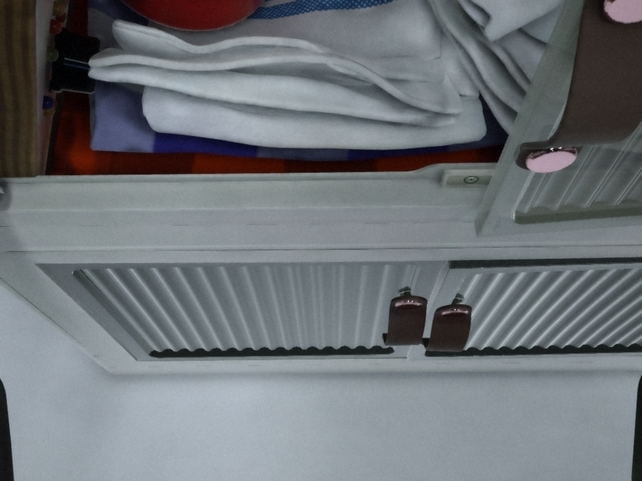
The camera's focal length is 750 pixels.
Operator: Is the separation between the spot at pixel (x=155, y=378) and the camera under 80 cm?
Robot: yes
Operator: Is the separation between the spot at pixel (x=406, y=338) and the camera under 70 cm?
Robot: yes
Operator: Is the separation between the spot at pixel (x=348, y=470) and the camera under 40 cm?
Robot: no
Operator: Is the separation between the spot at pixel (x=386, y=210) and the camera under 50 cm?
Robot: yes
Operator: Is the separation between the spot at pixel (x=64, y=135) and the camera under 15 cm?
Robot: no
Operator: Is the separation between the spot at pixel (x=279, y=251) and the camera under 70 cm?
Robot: yes
